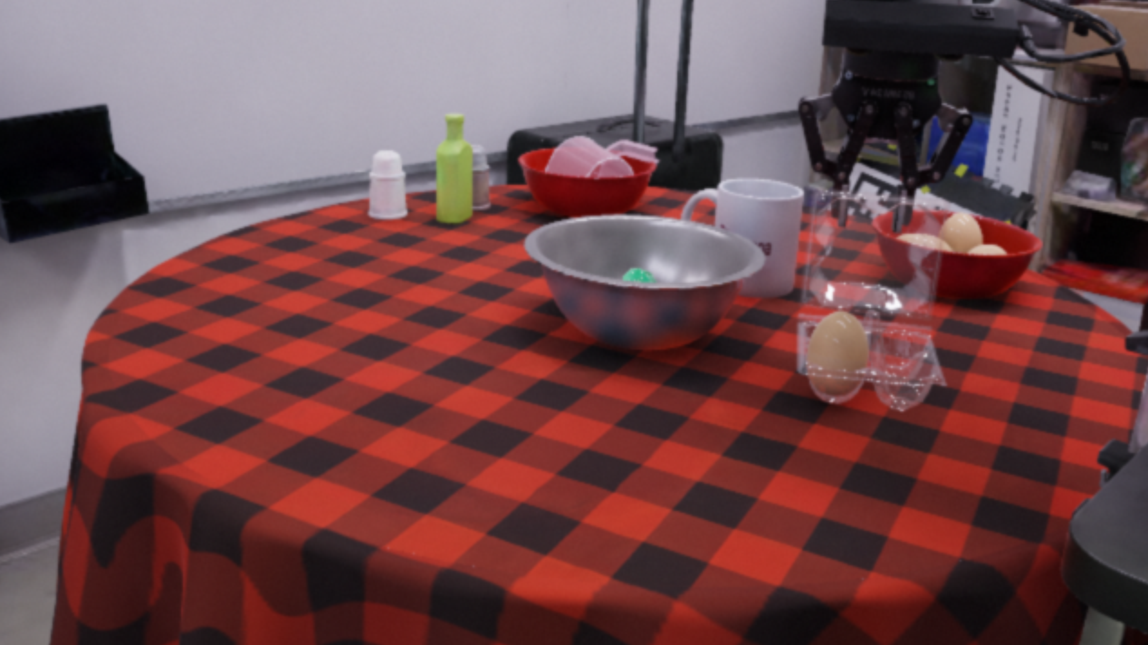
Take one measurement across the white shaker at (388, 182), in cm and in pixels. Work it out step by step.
Physical size: about 7.6 cm
Edge pixels: (388, 150), (388, 218)
Apparent size = 218 - 150 = 68 px
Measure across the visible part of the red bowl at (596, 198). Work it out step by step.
Physical size: about 13.9 cm
Edge pixels: (525, 179), (644, 191)
Apparent size = sqrt((644 - 525)^2 + (191 - 179)^2) = 120 px
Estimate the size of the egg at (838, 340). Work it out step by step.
Physical size: about 4.3 cm
Edge pixels: (838, 312), (838, 369)
Apparent size = 369 - 312 = 57 px
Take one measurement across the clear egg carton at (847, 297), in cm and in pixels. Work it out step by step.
Physical size: about 10.5 cm
Edge pixels: (800, 295), (934, 303)
Apparent size = sqrt((934 - 800)^2 + (303 - 295)^2) = 134 px
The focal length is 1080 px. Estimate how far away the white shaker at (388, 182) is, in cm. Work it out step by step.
Depth = focal length * physical size / apparent size = 1080 * 7.6 / 68 = 120.7 cm
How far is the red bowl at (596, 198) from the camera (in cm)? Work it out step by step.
Depth = focal length * physical size / apparent size = 1080 * 13.9 / 120 = 125.1 cm
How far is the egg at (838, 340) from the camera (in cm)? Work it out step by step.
Depth = focal length * physical size / apparent size = 1080 * 4.3 / 57 = 81.5 cm
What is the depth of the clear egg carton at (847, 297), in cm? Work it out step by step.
Depth = focal length * physical size / apparent size = 1080 * 10.5 / 134 = 84.6 cm
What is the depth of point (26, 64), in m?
1.624
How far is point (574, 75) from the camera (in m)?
2.444
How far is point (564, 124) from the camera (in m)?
2.440
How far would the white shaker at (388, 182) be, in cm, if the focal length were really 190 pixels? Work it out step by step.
Depth = focal length * physical size / apparent size = 190 * 7.6 / 68 = 21.2 cm
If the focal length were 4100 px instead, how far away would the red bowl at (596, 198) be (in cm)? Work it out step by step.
Depth = focal length * physical size / apparent size = 4100 * 13.9 / 120 = 474.9 cm
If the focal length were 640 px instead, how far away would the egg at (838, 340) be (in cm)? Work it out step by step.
Depth = focal length * physical size / apparent size = 640 * 4.3 / 57 = 48.3 cm
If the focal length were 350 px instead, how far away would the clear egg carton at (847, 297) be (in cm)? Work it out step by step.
Depth = focal length * physical size / apparent size = 350 * 10.5 / 134 = 27.4 cm
